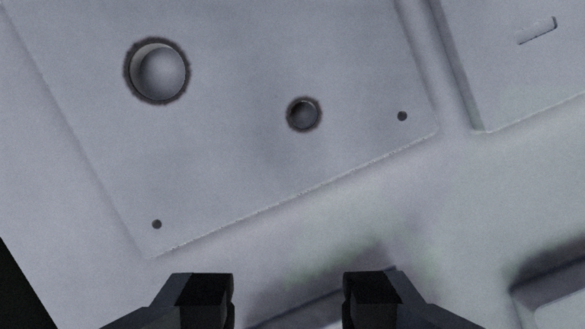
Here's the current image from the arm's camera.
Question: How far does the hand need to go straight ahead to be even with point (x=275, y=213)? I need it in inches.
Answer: About 1.5 in along the axis.

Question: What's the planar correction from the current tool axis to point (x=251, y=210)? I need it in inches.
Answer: Move 0.5 in left and 0.5 in up.

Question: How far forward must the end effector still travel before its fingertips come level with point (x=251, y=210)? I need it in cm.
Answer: Approximately 3.0 cm.

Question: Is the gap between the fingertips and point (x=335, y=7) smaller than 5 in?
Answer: yep

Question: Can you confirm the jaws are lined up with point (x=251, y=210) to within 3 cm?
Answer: yep

